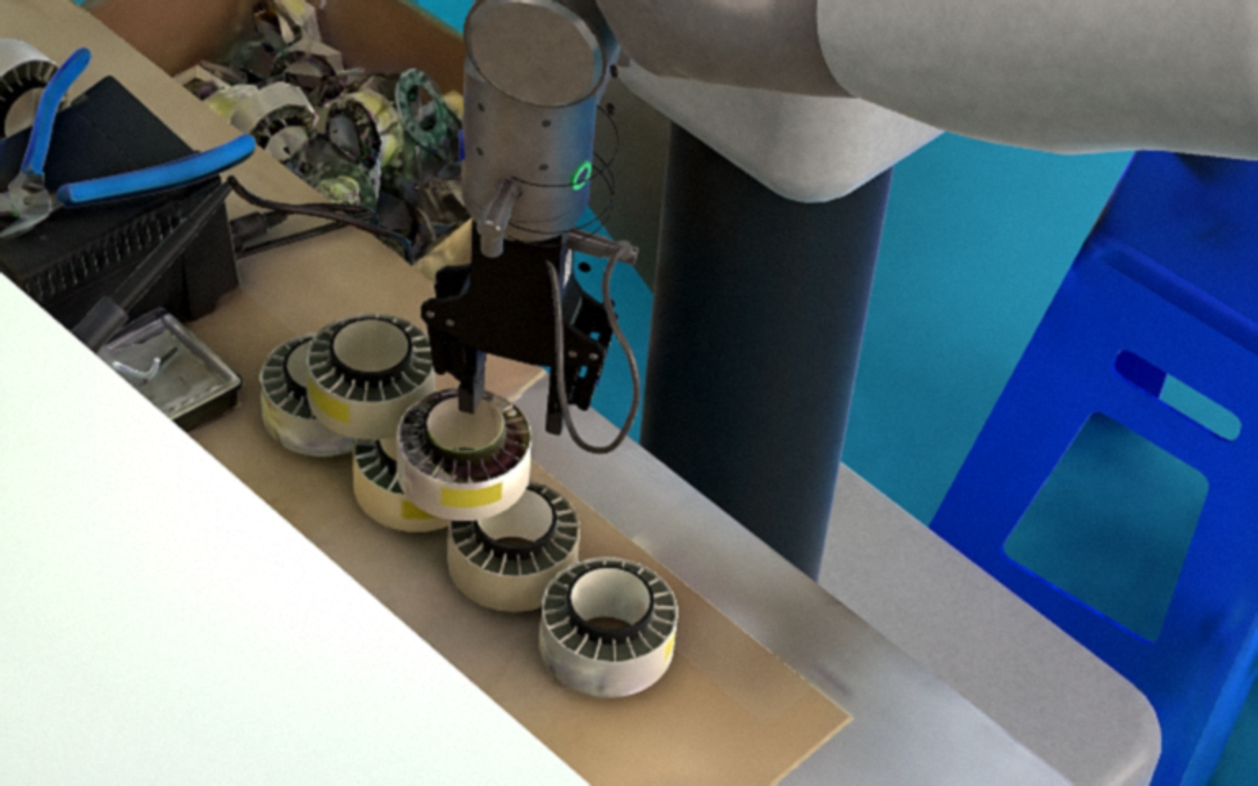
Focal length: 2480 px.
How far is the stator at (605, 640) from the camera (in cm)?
129.4
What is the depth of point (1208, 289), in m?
1.850
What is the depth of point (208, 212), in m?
1.294
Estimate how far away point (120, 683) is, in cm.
62.0
